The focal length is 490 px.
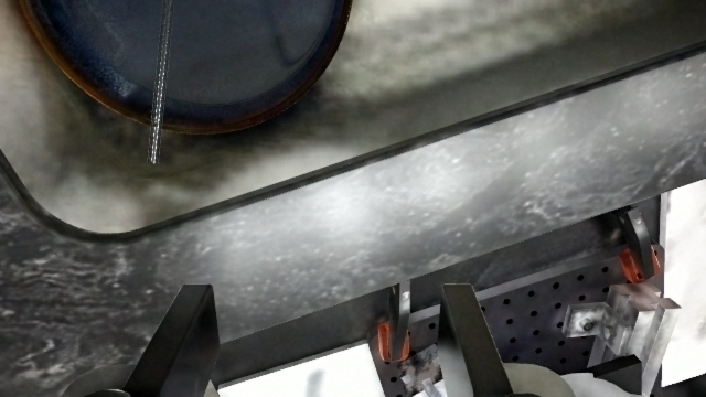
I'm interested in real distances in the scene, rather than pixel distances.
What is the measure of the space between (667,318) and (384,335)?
26.5cm

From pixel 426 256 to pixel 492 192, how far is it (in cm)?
5.6

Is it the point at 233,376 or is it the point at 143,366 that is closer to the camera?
the point at 143,366

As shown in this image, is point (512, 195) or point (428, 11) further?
point (428, 11)

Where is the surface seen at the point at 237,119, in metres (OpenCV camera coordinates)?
(-0.086, -0.059, 0.364)

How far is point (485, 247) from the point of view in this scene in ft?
1.001

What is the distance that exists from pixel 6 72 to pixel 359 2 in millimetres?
238

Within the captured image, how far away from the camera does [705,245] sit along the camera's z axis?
1.597 ft

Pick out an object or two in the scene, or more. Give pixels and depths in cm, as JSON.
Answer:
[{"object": "clear straw", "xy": [166, 32], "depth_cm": 33.0}]

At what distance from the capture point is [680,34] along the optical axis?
0.326 m

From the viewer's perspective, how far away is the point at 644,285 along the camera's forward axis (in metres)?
0.484

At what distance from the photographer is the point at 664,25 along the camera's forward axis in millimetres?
349

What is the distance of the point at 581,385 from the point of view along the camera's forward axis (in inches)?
17.52

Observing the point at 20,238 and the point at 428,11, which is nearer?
the point at 20,238

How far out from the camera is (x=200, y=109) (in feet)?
1.192

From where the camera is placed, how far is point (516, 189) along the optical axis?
0.291m

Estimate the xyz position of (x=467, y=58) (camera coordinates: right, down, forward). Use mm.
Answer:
(92, -112, 390)

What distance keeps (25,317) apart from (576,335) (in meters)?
0.470
